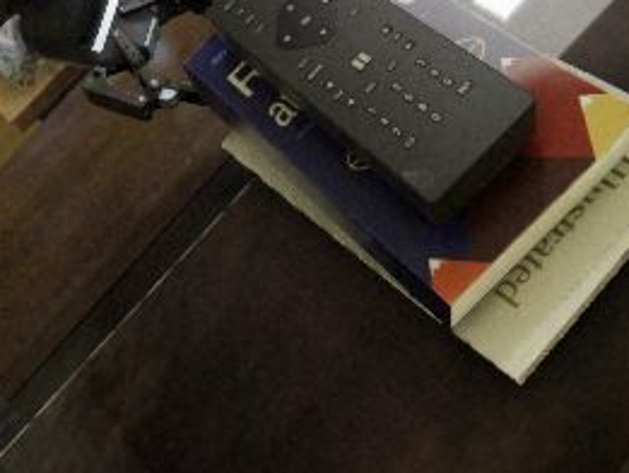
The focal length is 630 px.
Question: In terms of distance to the camera, which is greater: the spot at column 292, row 380 or the spot at column 150, row 228? Reply in plain English.
Answer: It would be the spot at column 150, row 228.

Question: So how far away from us is the black remote control @ column 290, row 30 in this picture? A rough figure will do. Reply in plain English.
Answer: It's about 0.29 m away.

Question: depth of the spot at column 251, row 107
A rough figure will do. Reply in plain English.
Answer: I'd say 0.31 m.

